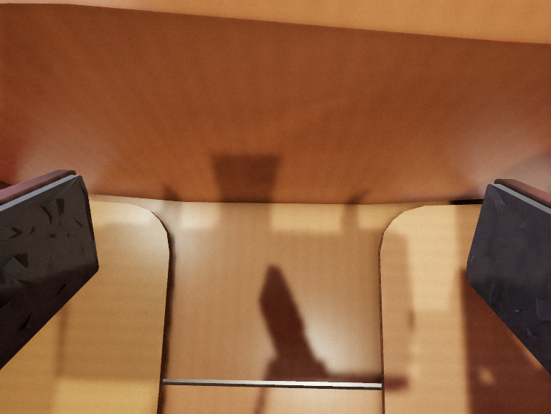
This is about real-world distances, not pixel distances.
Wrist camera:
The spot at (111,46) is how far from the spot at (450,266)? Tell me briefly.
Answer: Roughly 0.176 metres.
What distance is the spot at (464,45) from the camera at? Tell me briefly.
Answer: Approximately 0.080 metres.
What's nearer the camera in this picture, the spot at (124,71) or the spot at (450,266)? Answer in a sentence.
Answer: It looks like the spot at (124,71) is nearer.
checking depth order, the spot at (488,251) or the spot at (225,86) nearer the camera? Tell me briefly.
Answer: The spot at (488,251).
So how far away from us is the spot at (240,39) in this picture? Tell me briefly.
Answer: Maybe 0.084 metres.
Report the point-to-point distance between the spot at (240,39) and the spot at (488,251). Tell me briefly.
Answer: 0.074 metres
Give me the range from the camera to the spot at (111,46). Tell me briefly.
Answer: Somewhere near 0.090 metres.
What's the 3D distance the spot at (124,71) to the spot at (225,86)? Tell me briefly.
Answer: Roughly 0.029 metres in a straight line.
